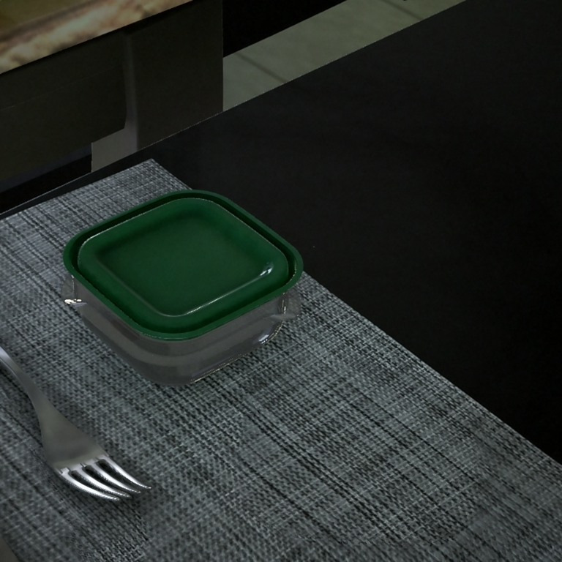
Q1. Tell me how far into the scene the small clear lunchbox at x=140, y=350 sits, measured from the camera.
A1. 63.5 centimeters.

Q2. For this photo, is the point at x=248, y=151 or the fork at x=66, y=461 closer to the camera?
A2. The fork at x=66, y=461.

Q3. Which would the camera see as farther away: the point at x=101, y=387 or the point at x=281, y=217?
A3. The point at x=281, y=217.

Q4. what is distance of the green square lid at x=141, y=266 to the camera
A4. 66.2 centimeters.

